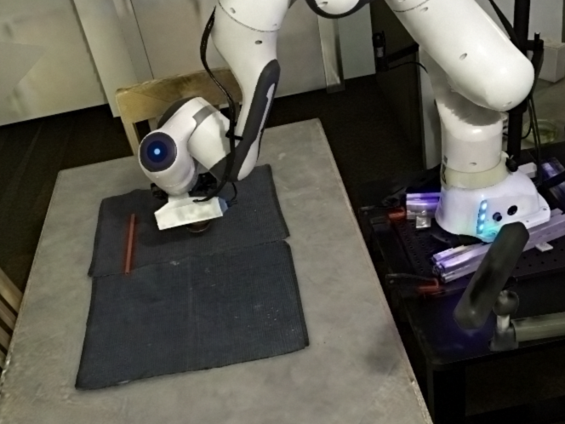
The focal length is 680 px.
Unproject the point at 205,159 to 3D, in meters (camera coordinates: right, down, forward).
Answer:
(-0.140, -0.094, 1.231)

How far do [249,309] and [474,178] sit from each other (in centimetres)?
49.7

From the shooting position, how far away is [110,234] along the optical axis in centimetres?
161.0

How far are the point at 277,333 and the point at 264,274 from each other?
0.177m

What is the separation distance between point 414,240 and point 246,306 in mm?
386

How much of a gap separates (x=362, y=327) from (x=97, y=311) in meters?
0.551

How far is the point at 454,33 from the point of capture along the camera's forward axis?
1087 mm

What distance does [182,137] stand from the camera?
3.938 feet

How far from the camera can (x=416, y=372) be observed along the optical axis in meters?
2.081

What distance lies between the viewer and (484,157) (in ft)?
4.102

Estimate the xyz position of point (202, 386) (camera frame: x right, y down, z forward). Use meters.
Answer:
(-0.140, 0.308, 1.179)

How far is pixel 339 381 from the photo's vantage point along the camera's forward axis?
114.2cm

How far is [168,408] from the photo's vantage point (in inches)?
45.36

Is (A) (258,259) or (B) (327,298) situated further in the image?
(A) (258,259)

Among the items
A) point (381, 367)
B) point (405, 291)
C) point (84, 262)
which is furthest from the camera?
point (84, 262)

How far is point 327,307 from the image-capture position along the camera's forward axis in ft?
4.243

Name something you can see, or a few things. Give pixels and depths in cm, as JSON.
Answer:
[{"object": "placemat", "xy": [214, 323], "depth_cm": 130.2}]

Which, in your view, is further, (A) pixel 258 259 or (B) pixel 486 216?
(A) pixel 258 259
